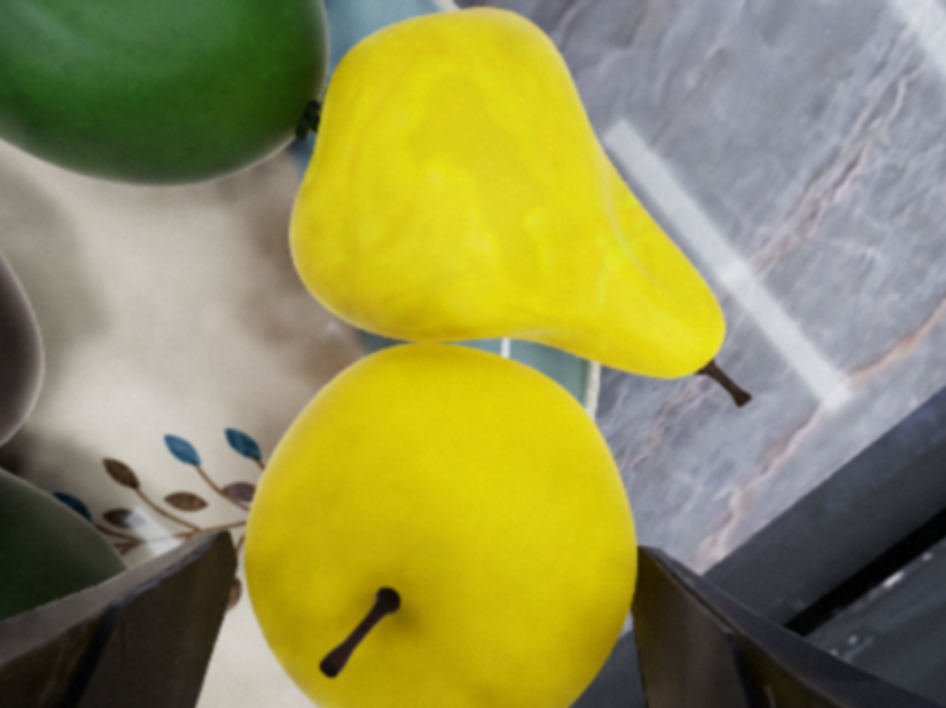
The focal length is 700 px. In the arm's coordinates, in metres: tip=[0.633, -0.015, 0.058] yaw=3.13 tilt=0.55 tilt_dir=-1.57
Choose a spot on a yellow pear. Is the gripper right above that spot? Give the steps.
Yellow pear: pixel (447, 147)
Where the gripper would land: (435, 470)
Gap right in the picture ≈ 0.000 m
Gap up in the picture ≈ 0.072 m
Picture right, in the arm's axes = (cos(yaw), sin(yaw)) = (cos(3.13), sin(3.13)) = (-1.000, 0.012)
Picture up, in the arm's axes = (-sin(yaw), cos(yaw)) = (-0.012, -1.000)
Move = gap right · picture right + gap up · picture up = 0.000 · (-1.000, 0.012) + 0.072 · (-0.012, -1.000) = (-0.001, -0.072) m
Goal = tip + move = (0.633, -0.015) + (-0.001, -0.072) = (0.632, -0.087) m
Length of the move = √((-0.001)² + (-0.072)²) = 0.072 m
Lined up (within 0.02 m)? 0.072 ≥ 0.02, so no
